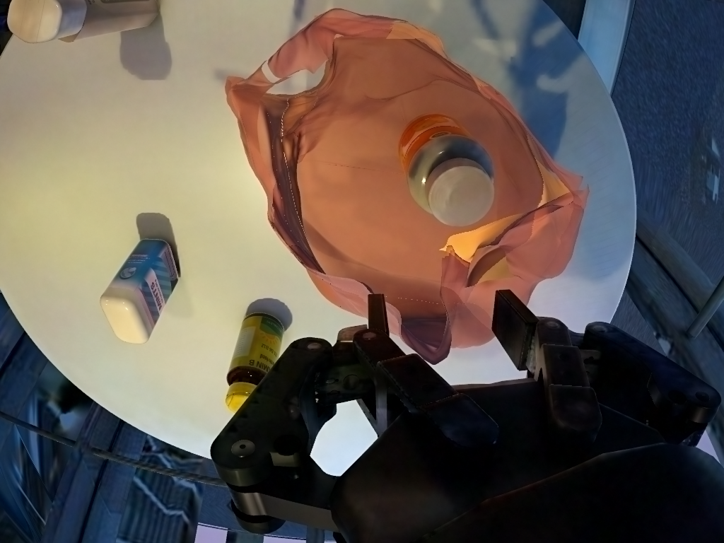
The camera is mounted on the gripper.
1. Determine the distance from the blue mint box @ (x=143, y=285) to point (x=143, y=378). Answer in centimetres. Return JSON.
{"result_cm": 30.1}
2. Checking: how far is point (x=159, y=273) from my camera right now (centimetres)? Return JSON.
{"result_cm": 31.6}
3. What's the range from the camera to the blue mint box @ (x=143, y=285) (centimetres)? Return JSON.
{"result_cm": 28.8}
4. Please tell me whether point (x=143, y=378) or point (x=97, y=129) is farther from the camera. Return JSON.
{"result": "point (x=143, y=378)"}
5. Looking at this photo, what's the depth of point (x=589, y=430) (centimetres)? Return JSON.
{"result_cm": 6.3}
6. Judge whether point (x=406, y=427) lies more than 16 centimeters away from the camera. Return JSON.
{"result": false}
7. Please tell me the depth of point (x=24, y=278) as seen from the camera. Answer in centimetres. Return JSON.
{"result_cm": 37.2}
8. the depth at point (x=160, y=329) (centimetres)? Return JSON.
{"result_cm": 42.4}
